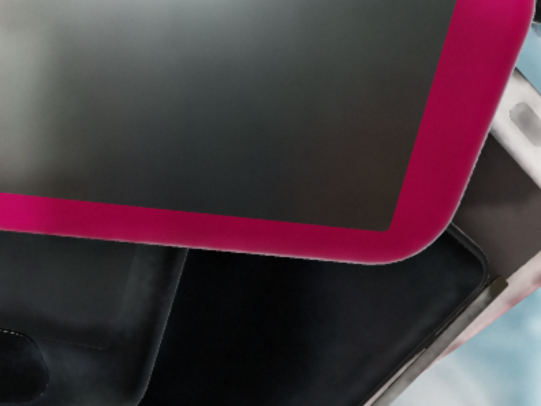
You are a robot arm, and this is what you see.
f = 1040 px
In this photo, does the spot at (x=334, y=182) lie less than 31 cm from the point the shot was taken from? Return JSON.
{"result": true}
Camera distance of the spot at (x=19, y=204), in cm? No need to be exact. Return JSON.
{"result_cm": 14}
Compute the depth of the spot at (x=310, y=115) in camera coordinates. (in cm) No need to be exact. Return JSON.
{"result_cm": 14}
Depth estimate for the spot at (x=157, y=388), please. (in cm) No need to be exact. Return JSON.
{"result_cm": 18}
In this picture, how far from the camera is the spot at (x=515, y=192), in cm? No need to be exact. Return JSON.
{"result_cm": 18}
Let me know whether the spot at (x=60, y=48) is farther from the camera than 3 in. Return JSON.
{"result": true}
